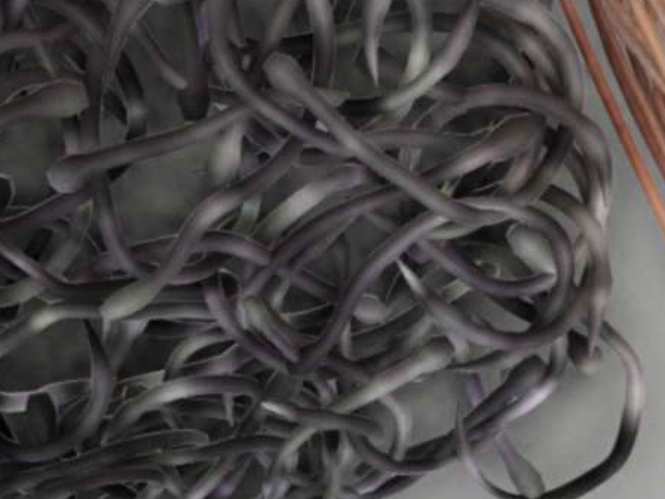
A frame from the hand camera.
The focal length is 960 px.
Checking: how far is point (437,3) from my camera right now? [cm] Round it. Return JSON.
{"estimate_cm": 9}
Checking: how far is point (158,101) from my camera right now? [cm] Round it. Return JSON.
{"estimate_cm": 9}
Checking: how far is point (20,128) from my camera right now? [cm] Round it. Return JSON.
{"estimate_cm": 9}
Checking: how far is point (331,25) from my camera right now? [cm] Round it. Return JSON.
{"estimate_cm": 8}
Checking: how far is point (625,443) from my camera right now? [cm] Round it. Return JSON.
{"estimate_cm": 9}
